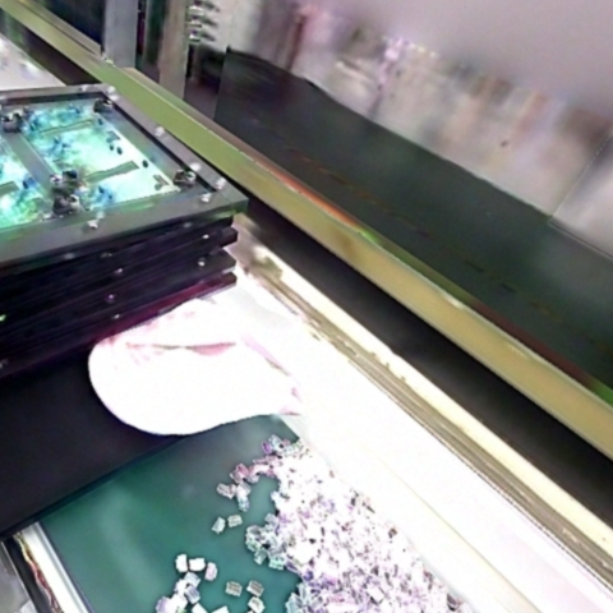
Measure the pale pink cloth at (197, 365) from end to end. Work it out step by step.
Real size ≈ 13.7 cm
Opposite edges: (92, 382), (262, 355)
Apparent size = √((262 - 92)² + (382 - 355)²) = 172 px
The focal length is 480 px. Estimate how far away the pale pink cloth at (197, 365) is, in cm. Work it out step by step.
Distance = focal length · real size / apparent size = 480 · 13.7 / 172 = 38.2 cm
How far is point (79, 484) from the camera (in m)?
0.32
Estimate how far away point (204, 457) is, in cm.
37.9
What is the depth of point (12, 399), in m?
0.36
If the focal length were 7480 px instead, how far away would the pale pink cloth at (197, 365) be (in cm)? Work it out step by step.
Distance = focal length · real size / apparent size = 7480 · 13.7 / 172 = 595.8 cm
